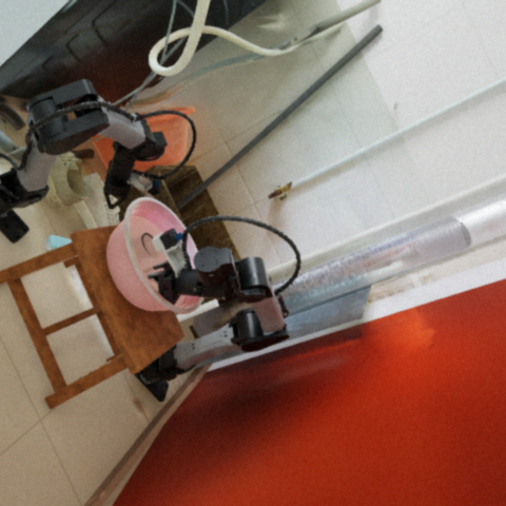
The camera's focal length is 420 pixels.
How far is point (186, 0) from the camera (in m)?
1.08
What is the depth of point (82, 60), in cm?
113.2
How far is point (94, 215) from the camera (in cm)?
126.8
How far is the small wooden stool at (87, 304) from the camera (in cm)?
86.4
